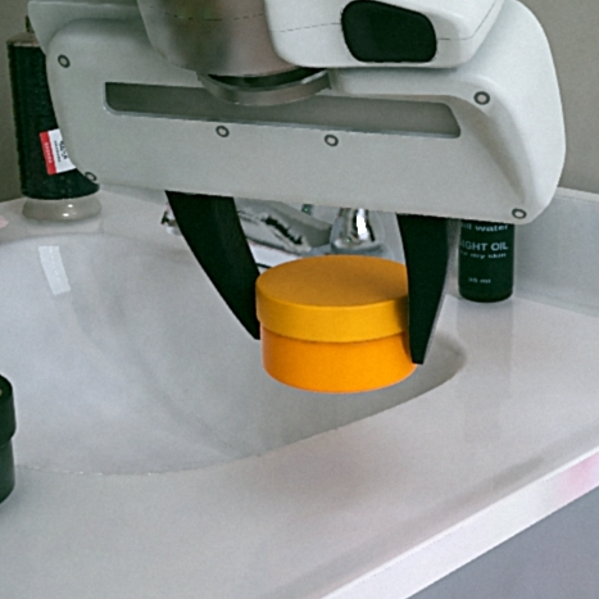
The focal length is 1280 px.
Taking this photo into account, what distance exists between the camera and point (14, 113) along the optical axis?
0.991 m

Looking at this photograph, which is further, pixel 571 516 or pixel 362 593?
pixel 571 516

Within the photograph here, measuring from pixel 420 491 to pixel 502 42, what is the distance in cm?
21.1

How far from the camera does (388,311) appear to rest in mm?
540

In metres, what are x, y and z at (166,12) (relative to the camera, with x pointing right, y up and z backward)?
(-0.044, 0.095, -0.428)

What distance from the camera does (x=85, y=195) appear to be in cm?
100.6

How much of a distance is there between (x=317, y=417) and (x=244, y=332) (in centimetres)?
8.8

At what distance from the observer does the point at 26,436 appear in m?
0.889

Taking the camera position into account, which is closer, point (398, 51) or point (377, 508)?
point (398, 51)

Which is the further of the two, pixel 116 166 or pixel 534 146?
pixel 116 166

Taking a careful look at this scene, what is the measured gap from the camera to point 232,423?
0.908m

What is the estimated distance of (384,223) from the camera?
0.891 meters

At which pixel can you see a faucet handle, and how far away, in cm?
(358,239), 82.6 cm

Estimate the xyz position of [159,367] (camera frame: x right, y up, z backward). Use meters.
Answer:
(-0.103, -0.050, -0.948)

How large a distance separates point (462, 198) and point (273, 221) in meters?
0.373

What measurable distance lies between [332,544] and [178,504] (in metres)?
0.075

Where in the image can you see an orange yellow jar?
[394, 357]

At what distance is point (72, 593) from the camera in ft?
1.592

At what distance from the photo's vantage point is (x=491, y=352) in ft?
2.350
